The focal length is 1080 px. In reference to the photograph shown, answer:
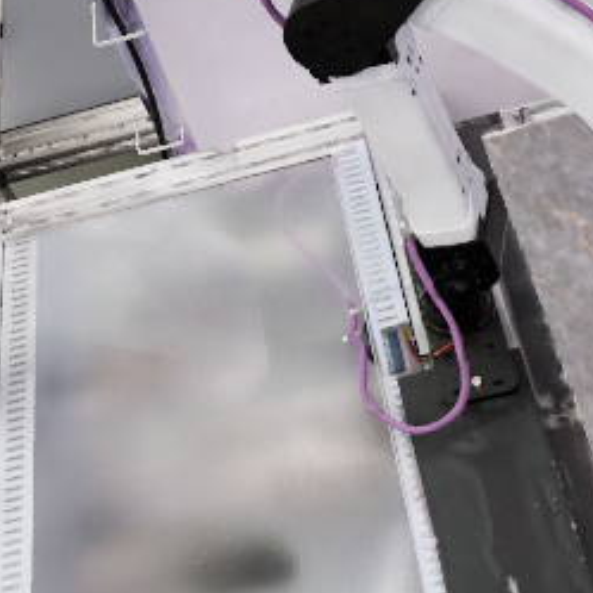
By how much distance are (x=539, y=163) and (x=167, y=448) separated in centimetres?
47.6

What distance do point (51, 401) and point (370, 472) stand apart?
0.334m

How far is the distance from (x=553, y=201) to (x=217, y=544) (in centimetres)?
47.3

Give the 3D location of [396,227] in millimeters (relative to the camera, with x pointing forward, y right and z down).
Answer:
(1101, 102, -70)

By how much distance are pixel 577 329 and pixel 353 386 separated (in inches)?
8.35

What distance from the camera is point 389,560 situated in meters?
0.884

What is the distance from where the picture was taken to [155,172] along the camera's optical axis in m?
1.239

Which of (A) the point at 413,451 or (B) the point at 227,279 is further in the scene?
(B) the point at 227,279

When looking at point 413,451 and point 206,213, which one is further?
point 206,213

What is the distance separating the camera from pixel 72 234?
1195mm

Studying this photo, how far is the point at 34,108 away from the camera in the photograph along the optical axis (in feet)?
4.406

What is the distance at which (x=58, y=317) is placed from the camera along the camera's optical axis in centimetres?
112.7

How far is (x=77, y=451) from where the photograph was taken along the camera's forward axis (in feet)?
3.351

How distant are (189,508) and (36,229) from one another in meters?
0.416

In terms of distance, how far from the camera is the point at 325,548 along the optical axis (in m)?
0.904

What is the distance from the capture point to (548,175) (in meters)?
1.098

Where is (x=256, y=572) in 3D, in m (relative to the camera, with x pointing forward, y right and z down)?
(0.906, -0.034, 0.233)

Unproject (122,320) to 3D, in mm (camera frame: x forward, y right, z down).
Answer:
(1106, -176, 25)

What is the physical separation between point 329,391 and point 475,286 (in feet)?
0.589

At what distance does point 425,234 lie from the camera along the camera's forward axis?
87.2cm
